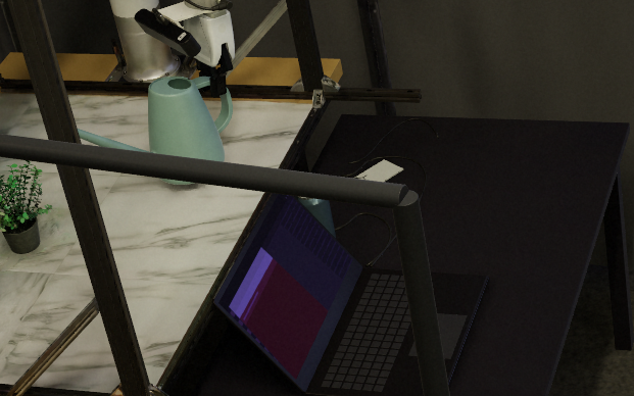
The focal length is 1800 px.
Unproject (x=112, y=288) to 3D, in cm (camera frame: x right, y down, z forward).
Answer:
(-30.7, 13.6, 269.8)

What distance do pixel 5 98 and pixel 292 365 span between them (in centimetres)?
101.5

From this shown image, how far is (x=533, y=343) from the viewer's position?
3132 mm

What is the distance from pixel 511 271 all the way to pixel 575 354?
27.76 inches

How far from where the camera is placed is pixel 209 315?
119.48 inches

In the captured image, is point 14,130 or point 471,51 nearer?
point 14,130

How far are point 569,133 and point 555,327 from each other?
0.62 m

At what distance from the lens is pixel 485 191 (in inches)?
139.19

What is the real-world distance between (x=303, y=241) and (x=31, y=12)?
0.97 meters

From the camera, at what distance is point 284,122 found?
11.433 feet

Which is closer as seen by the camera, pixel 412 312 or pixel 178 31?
pixel 412 312

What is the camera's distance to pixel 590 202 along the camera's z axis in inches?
135.73

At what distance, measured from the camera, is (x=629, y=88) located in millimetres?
3872

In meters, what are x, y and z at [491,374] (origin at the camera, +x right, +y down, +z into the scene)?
(0.300, 0.302, 3.083)

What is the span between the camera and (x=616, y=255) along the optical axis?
149.16 inches

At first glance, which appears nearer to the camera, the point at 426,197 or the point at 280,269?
the point at 280,269

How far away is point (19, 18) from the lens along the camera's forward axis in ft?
8.04
